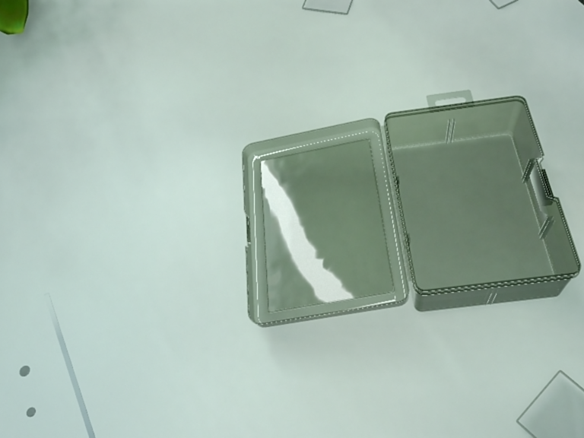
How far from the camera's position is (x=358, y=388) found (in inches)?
17.20

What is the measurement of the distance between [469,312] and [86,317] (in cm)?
30.0

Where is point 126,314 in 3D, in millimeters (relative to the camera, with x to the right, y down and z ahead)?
(-132, 76, 488)

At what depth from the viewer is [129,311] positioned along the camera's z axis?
1.606ft

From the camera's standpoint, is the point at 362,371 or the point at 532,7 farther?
the point at 532,7

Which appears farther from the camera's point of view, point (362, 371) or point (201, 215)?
point (201, 215)

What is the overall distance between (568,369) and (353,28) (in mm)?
371

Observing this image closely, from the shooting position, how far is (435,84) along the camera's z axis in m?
0.56

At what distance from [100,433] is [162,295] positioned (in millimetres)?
111

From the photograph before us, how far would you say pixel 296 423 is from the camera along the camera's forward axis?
431mm

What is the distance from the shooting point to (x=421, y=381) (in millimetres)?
434

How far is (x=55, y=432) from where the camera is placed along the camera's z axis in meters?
0.45

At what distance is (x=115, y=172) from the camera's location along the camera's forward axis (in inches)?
21.99

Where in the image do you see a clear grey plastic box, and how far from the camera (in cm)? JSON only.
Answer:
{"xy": [332, 207], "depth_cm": 48.3}

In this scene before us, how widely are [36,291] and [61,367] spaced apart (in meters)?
0.07

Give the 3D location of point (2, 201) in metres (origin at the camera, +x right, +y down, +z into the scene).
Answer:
(-0.263, -0.016, 0.558)

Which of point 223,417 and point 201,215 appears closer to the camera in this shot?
point 223,417

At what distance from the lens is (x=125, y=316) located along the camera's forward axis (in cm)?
48.8
